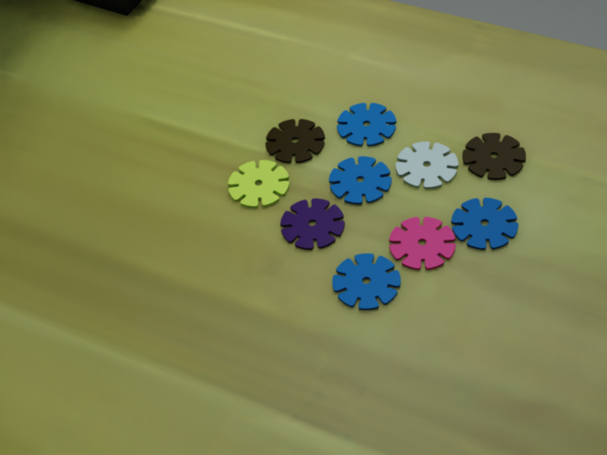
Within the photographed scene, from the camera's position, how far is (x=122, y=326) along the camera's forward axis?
0.474m

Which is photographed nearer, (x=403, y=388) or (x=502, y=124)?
(x=403, y=388)

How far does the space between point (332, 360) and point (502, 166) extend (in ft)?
0.475

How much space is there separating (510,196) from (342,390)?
141 millimetres

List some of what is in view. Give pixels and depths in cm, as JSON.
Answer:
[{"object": "purple snowflake block", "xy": [301, 232], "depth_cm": 49.9}, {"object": "brown snowflake block", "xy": [497, 169], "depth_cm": 51.3}, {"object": "pink snowflake block", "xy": [418, 250], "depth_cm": 48.4}, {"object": "blue snowflake block", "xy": [355, 119], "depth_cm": 54.6}]

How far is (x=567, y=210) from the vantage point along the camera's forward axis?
1.623ft

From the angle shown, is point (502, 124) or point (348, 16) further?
point (348, 16)

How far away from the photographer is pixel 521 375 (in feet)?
1.436

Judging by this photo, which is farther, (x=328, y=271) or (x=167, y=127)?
(x=167, y=127)

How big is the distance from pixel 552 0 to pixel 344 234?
4.561ft

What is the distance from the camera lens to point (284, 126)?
0.548m

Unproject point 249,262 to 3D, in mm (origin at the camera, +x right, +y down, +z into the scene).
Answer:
(-27, 18, 492)

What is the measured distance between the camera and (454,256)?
483mm

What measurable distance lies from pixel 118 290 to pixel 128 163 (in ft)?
0.286

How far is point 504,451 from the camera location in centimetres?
41.6

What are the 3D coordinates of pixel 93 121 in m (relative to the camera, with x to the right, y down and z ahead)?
(-0.121, -0.062, 0.568)

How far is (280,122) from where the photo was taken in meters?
0.550

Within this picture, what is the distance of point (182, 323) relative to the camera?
18.60 inches
